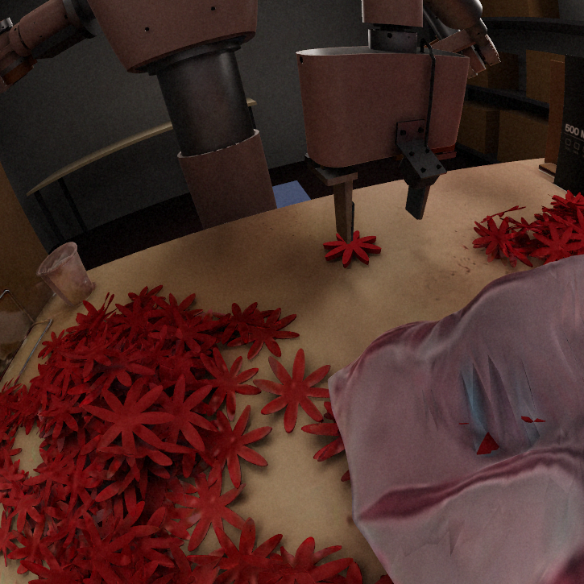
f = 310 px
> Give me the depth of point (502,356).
0.103 m
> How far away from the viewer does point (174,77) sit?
0.428 m
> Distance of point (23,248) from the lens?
0.351 m
